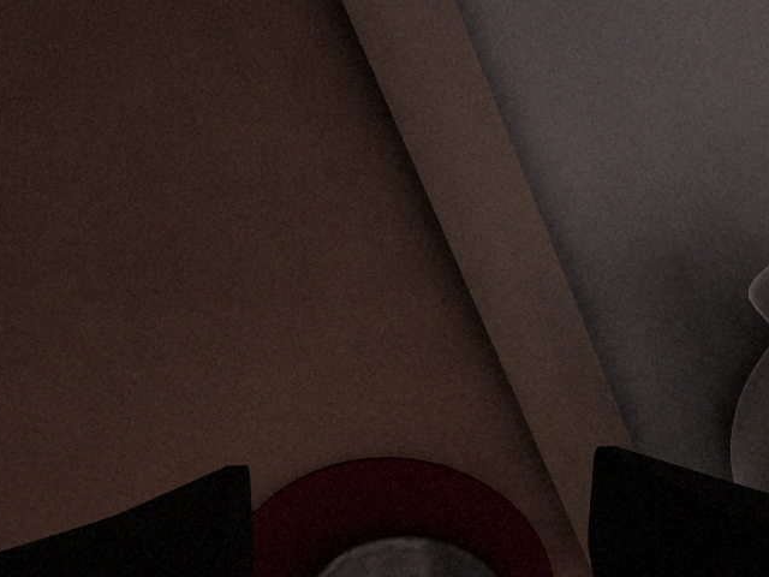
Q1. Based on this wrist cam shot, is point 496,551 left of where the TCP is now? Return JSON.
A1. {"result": false}

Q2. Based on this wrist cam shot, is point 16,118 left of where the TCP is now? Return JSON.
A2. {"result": true}

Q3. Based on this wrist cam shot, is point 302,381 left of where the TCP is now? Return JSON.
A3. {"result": true}

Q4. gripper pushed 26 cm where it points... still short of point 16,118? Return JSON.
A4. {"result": false}

